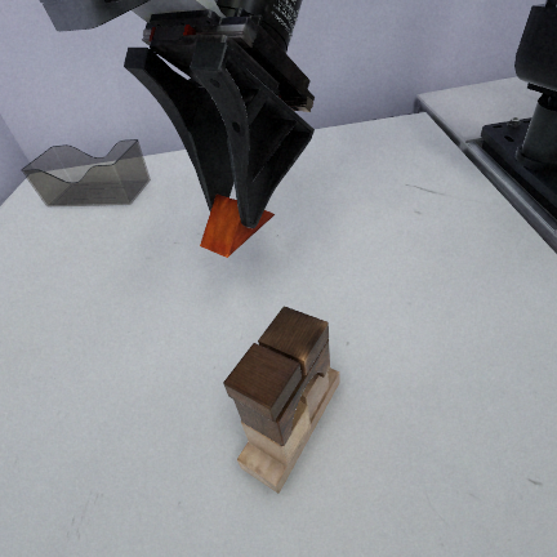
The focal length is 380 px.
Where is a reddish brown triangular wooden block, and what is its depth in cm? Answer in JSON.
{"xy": [215, 237], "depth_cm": 28.2}
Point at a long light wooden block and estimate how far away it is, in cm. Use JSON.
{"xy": [262, 468], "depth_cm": 23.4}
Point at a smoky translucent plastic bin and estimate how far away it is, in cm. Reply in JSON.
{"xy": [56, 181], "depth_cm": 54.6}
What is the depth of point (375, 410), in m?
0.264
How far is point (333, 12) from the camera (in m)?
0.567
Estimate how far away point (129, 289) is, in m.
0.410
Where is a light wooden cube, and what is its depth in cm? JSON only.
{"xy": [277, 450], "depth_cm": 22.0}
